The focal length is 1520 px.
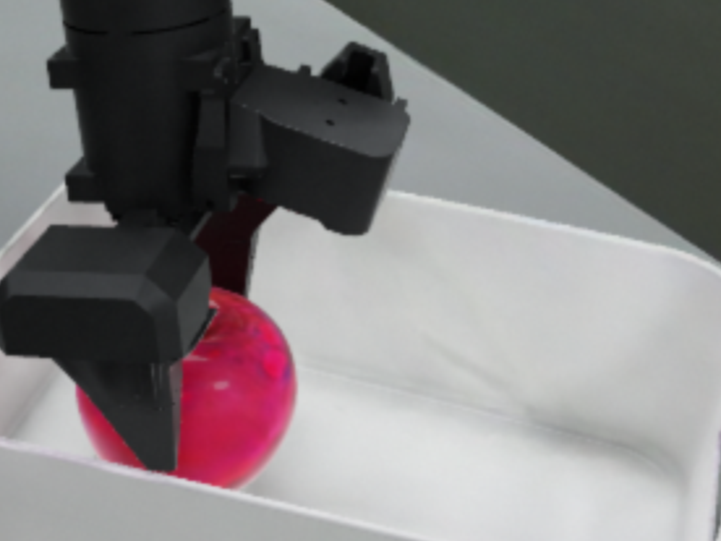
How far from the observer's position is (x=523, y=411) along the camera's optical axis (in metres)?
0.658

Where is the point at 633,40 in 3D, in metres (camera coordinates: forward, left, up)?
(1.735, -0.310, 0.261)

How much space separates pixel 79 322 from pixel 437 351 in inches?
9.20

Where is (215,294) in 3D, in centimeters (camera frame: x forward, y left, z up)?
(57.2, 5.5, -0.9)

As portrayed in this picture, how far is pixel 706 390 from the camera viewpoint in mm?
614

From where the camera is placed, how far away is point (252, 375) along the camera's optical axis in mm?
540

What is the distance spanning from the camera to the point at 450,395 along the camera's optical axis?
0.663 meters

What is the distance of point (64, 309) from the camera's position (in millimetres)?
456

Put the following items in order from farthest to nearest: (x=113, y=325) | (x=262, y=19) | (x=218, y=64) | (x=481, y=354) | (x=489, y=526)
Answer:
(x=262, y=19) → (x=481, y=354) → (x=489, y=526) → (x=218, y=64) → (x=113, y=325)

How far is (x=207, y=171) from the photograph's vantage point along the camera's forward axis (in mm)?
498

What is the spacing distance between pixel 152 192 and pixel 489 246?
0.585 feet

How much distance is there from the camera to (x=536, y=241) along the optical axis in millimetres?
628

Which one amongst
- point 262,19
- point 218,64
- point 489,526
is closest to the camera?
point 218,64

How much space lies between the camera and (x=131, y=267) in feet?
1.496

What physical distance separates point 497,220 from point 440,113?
29.1 cm

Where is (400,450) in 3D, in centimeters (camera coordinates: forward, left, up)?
(63.1, -1.7, -7.5)

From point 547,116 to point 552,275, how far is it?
1.270m

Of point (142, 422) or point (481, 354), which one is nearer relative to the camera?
point (142, 422)

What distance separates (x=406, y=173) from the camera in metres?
0.841

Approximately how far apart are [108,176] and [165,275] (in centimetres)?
6.6

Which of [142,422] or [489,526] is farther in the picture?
[489,526]

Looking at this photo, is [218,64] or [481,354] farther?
[481,354]

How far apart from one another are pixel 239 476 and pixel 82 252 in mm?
125
